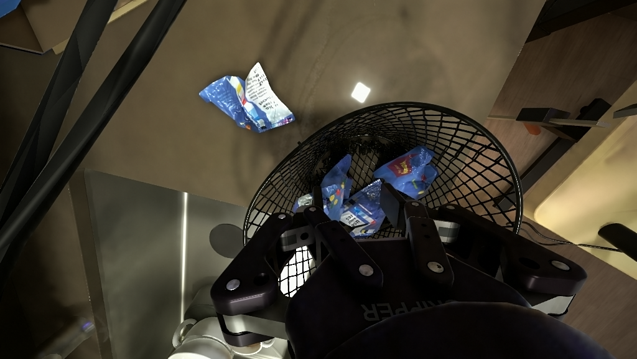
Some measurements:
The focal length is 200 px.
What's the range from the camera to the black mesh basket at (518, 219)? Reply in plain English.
The camera is 12.7 centimetres from the black mesh basket at (518, 219).
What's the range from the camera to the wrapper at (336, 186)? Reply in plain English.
The camera is 17.6 centimetres from the wrapper at (336, 186).
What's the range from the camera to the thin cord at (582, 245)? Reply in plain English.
The camera is 30.1 centimetres from the thin cord at (582, 245).
